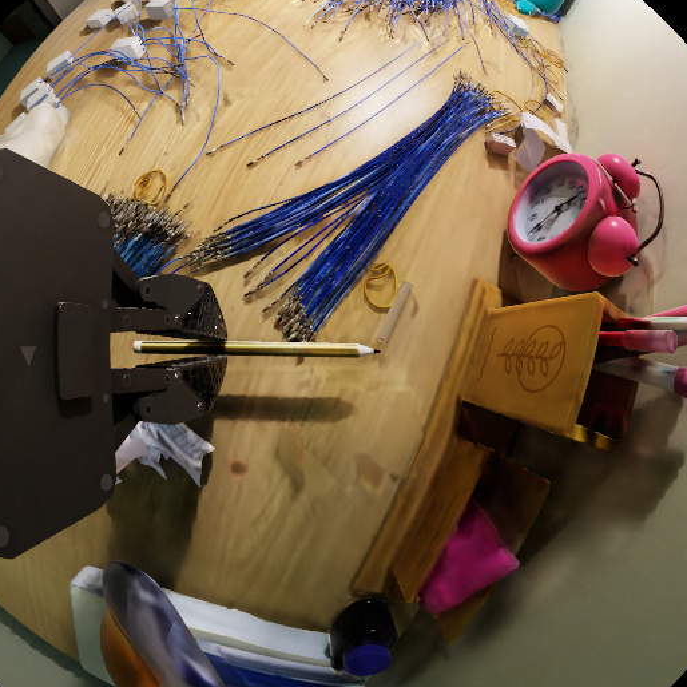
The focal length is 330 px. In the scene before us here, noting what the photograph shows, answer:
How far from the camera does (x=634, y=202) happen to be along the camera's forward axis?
0.14m

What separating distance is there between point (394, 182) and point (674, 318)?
0.666 feet

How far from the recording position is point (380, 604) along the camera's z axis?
0.22m

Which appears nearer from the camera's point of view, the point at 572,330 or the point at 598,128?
the point at 572,330

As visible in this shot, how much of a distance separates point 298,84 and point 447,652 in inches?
19.54

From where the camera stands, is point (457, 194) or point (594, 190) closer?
point (594, 190)

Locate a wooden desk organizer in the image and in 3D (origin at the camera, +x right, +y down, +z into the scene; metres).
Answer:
(457, 461), at (0.083, 0.085, 0.215)

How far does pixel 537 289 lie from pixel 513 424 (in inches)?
4.61

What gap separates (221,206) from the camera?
8.53 inches

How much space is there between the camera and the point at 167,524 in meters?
0.21

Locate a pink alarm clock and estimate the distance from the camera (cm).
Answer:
(552, 215), 19.5 cm

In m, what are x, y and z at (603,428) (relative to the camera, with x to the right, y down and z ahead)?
(0.149, 0.046, 0.140)

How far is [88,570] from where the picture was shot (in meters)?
0.19

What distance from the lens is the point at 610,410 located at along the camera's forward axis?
5.47 inches

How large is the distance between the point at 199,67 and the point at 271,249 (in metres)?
0.22

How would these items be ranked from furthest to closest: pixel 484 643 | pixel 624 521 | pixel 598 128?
pixel 598 128
pixel 484 643
pixel 624 521

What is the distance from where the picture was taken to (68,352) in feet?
0.17

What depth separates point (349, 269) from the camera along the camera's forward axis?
227 millimetres

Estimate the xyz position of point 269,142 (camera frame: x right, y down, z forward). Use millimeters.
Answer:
(-58, -161, 221)
